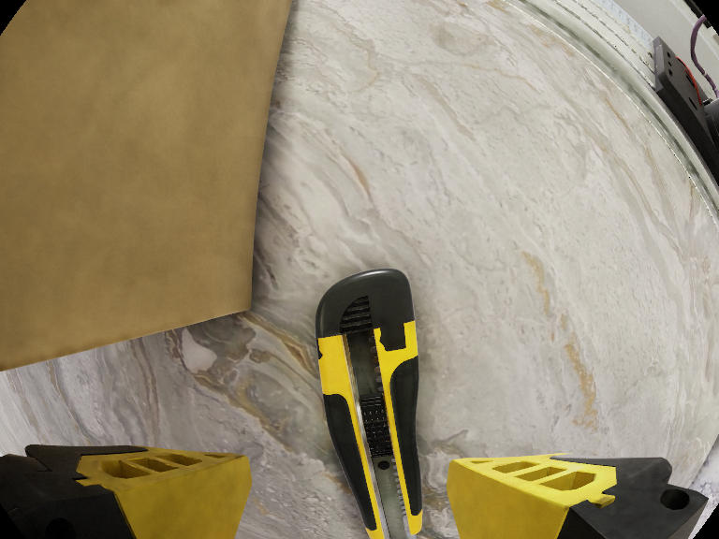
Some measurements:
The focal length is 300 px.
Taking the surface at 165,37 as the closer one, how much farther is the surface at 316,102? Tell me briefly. 8.3 centimeters farther.
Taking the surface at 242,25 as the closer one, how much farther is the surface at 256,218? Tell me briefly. 4.8 centimeters farther.
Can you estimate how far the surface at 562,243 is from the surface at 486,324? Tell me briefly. Around 5.8 centimeters.
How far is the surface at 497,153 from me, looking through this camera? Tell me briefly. Somewhere near 12.5 centimeters.
